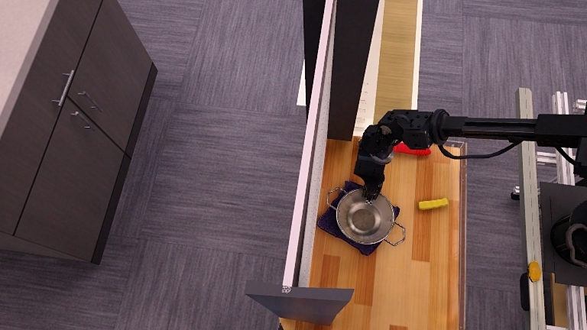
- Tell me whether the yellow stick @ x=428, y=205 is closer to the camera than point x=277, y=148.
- yes
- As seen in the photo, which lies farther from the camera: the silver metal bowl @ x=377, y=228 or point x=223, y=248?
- That would be point x=223, y=248.
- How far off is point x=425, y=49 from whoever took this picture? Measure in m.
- Its depth is about 1.6 meters.
